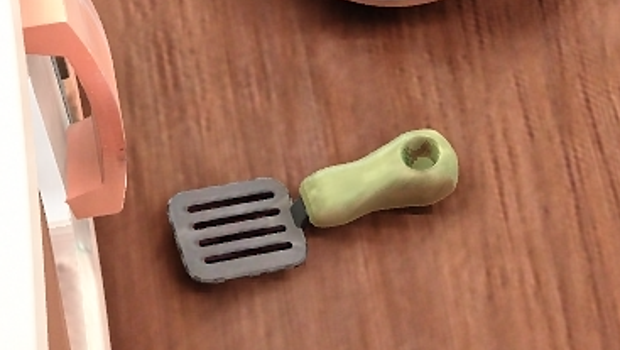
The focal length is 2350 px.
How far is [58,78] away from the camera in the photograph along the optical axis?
685 millimetres

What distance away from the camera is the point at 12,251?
1.762 ft

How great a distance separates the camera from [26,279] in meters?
0.533

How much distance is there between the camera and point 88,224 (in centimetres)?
69.2

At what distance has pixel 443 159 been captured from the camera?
27.61 inches

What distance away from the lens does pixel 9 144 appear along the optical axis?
1.812 feet

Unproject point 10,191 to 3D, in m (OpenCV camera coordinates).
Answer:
(-0.069, 0.004, 0.545)

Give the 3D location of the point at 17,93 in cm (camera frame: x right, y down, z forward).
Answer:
(-6.9, -1.9, 56.1)

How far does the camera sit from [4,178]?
0.548 meters

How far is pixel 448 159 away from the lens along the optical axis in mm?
702

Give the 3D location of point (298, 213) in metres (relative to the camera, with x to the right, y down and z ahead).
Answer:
(-0.004, 0.012, 0.709)

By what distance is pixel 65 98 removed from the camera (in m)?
0.697
